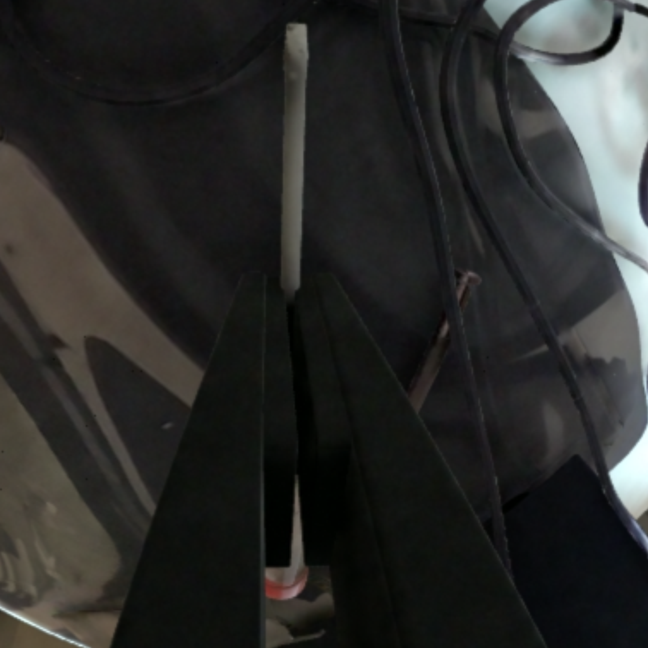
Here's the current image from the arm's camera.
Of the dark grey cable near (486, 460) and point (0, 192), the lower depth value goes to point (0, 192).
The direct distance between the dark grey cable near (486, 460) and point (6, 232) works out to 15.7 cm.
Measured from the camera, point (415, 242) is 10.2 cm away.
